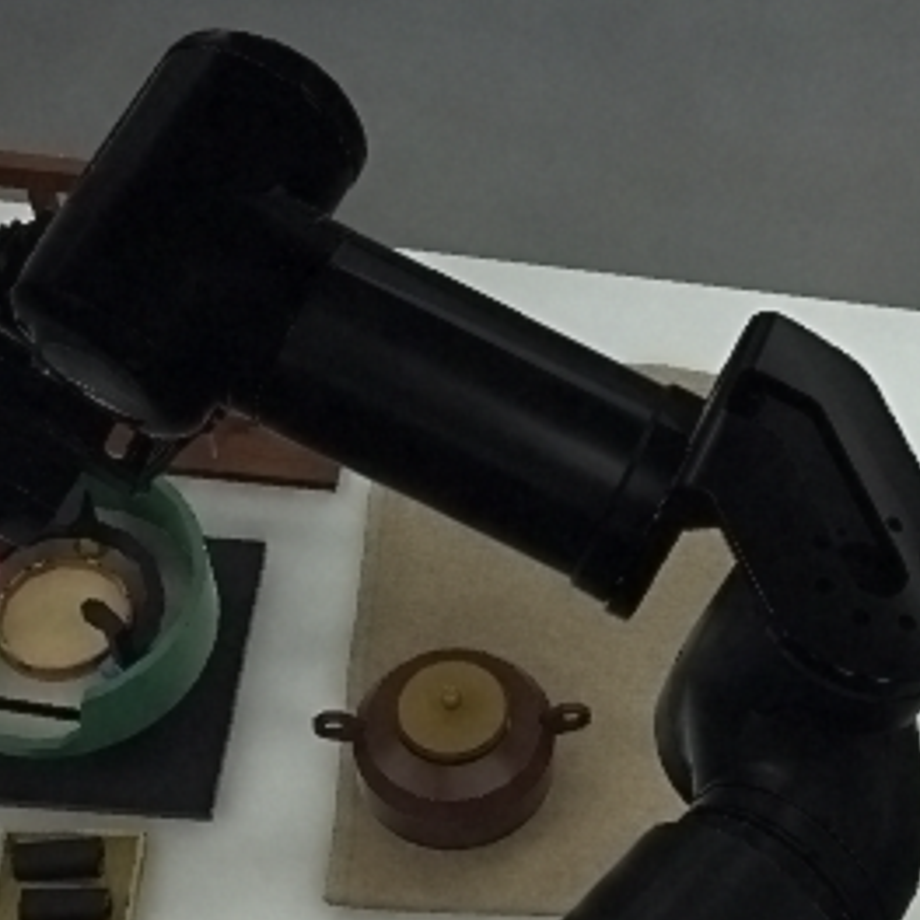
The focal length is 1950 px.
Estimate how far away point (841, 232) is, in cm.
252.0
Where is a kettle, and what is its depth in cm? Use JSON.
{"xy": [428, 750], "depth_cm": 108.2}
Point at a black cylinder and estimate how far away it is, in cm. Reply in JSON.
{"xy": [78, 855], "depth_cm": 108.9}
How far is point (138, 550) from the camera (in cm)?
114.5
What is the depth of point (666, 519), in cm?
62.1
